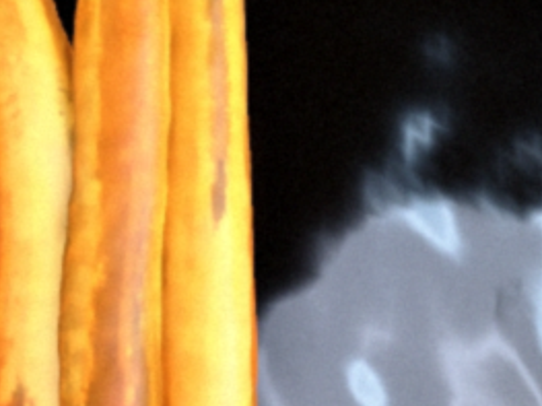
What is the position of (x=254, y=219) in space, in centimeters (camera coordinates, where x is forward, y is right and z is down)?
(26.7, -0.6, 0.6)

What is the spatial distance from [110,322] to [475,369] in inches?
4.99

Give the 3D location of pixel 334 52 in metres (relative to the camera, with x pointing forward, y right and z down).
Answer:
(0.271, 0.024, -0.056)

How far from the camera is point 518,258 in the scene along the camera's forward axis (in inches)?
10.50

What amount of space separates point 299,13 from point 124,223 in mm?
102

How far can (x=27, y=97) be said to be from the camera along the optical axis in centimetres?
23.9

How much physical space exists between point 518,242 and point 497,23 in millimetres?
81

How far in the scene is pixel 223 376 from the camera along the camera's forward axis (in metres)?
0.240

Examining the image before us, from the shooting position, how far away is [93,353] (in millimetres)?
235

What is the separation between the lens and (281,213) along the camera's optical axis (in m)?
0.266

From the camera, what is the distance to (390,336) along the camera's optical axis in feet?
0.874

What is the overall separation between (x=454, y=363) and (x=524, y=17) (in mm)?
129

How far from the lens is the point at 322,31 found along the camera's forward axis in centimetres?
27.1

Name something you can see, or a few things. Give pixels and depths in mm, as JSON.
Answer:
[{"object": "fried dough stick", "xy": [141, 186], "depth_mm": 239}]

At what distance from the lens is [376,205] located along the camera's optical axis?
267mm
